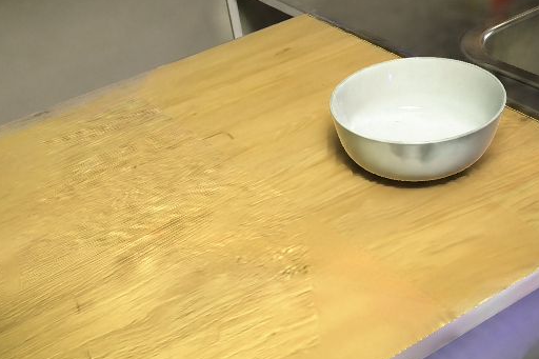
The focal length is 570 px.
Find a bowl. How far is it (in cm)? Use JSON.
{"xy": [381, 133], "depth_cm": 65.8}
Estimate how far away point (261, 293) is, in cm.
50.4
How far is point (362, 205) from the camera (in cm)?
57.5
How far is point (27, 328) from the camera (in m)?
0.517
